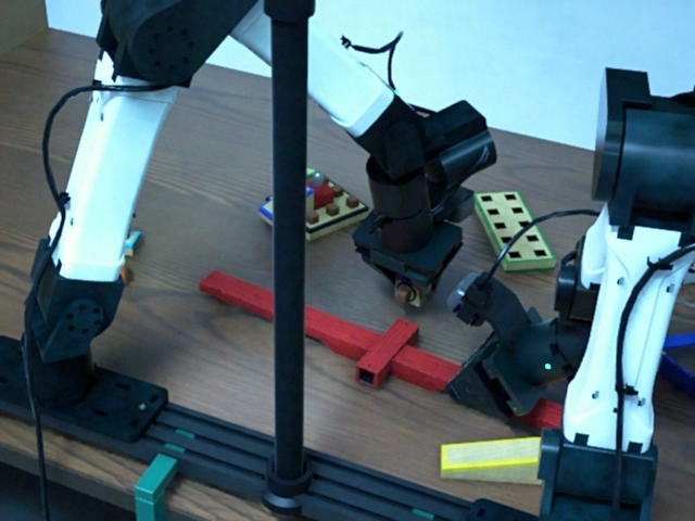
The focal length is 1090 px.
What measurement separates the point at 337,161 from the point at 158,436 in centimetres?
60.8

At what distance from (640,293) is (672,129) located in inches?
4.58

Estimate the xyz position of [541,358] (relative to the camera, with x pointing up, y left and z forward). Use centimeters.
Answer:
(-9.1, -18.0, 101.0)

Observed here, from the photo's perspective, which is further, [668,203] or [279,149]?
[279,149]

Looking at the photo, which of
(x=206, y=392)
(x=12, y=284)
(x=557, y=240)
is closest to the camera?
(x=206, y=392)

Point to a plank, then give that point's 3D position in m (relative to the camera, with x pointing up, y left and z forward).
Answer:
[401,334], at (-0.079, -0.057, 1.157)

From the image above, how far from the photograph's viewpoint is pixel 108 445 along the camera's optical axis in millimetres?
1014

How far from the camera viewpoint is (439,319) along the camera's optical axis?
1224mm

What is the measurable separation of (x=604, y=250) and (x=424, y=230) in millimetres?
281

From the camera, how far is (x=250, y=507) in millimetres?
989

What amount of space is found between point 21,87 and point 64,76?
71 millimetres

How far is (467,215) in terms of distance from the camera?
1183mm

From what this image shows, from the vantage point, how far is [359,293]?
125.9 centimetres

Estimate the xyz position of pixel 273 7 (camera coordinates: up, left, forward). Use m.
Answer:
(0.160, 0.047, 0.685)

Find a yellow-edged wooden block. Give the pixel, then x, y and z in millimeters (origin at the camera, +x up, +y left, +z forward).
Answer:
(503, 457), at (-184, -146, 1016)

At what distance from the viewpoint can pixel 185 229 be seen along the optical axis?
1.356 m

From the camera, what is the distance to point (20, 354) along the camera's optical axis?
3.527 feet

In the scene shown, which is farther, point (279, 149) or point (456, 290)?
point (456, 290)

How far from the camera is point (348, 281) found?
127.8 cm
